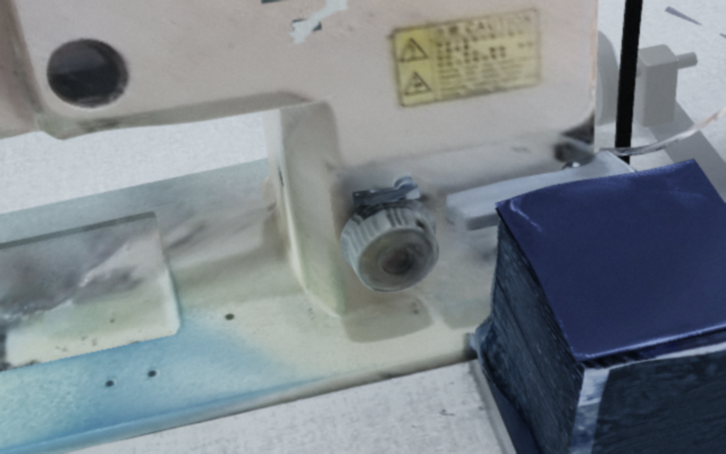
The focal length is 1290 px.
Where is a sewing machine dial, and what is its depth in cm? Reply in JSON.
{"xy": [393, 234], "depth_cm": 55.9}
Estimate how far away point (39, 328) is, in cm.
63.8
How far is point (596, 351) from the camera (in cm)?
47.0
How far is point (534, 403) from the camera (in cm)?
52.9
